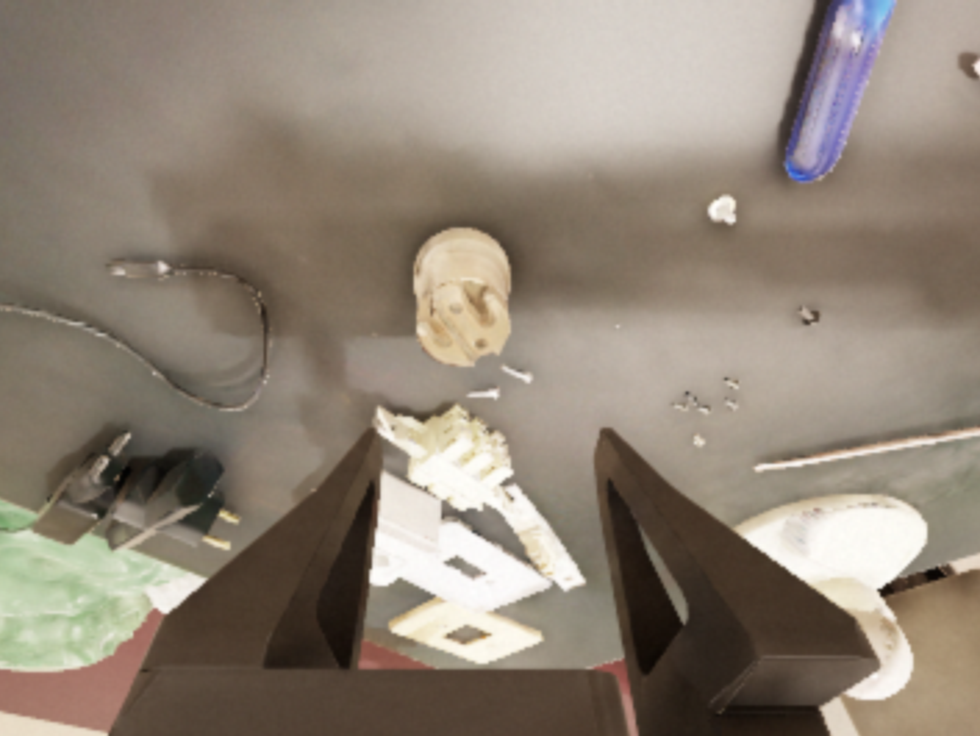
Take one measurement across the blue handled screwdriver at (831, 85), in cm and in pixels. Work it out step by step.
Real size ≈ 1.8 cm
Edges: (808, 77), (863, 97)
Size in the image = √((863 − 808)² + (97 − 77)²) = 59 px
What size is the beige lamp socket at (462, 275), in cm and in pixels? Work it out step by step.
Real size ≈ 5.5 cm
Edges: (462, 227), (462, 365)
Size in the image = 365 − 227 = 138 px
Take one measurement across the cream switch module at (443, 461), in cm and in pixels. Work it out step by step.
Real size ≈ 4.5 cm
Edges: (426, 485), (476, 419)
Size in the image = √((476 − 426)² + (485 − 419)²) = 83 px
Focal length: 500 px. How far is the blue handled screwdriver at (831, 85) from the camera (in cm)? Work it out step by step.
Distance = focal length × real size ÷ size in the image = 500 × 1.8 ÷ 59 = 15.3 cm
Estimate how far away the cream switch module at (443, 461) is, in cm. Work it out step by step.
Distance = focal length × real size ÷ size in the image = 500 × 4.5 ÷ 83 = 27.1 cm
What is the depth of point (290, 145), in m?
0.180
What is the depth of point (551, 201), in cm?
19.4
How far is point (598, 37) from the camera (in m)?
0.159
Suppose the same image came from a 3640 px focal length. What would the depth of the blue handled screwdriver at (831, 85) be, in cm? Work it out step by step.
Distance = focal length × real size ÷ size in the image = 3640 × 1.8 ÷ 59 = 111.1 cm
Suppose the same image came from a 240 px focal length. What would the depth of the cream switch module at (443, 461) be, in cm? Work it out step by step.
Distance = focal length × real size ÷ size in the image = 240 × 4.5 ÷ 83 = 13.0 cm
